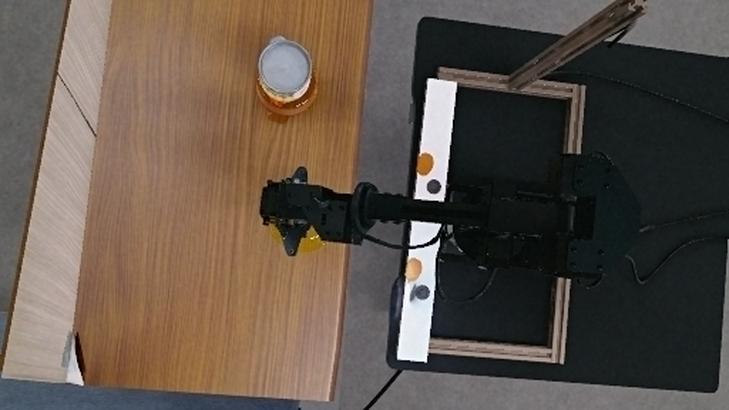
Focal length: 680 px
Prompt: Please tell me the depth of the clear orange pot at <278, 111> as seen from the camera.
Response: 0.901 metres.

Prompt: How far are the clear orange pot at <278, 111> and the spot at <668, 318> from each other?
Response: 0.653 metres.

Prompt: what depth is the spot at <647, 286> at
Response: 1.013 metres.

Prompt: Is the spot at <141, 96> at less than 2 metres from the camera?
Response: Yes.

Prompt: How far apart, point to point, are the spot at <647, 286> and the spot at <150, 268>?
Response: 0.718 metres.

Prompt: Is the spot at <668, 318> less than 2 metres out from the lens?
Response: Yes.

Prompt: Based on this photo, what's the distance between the spot at <141, 96> and the spot at <140, 202>?
Response: 0.142 metres.

Prompt: Range to the spot at <150, 268>?
Response: 0.889 metres.

